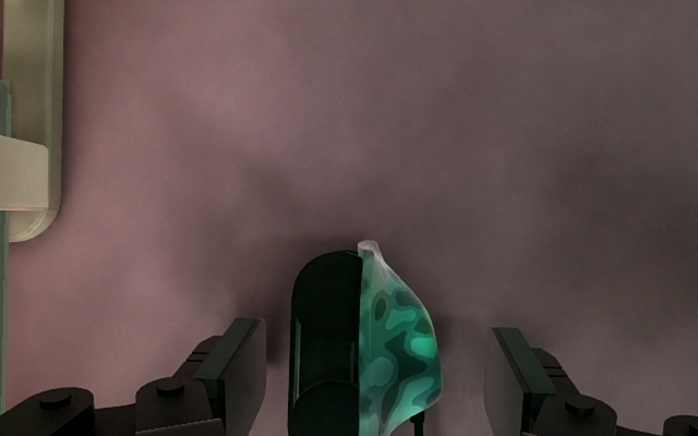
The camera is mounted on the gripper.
From the look of it, the spot at pixel (x=31, y=12) is 159 millimeters from the camera.
In camera coordinates, the spot at pixel (x=431, y=332) has a depth of 136 millimeters.
The spot at pixel (x=322, y=428) is at a depth of 128 millimeters.
The spot at pixel (x=182, y=434) lies at roughly 84 millimeters from the camera.
The distance from the camera to the spot at pixel (x=95, y=430) is 103 millimeters.
In this image, the depth of the spot at pixel (x=514, y=336) is roughly 138 millimeters.
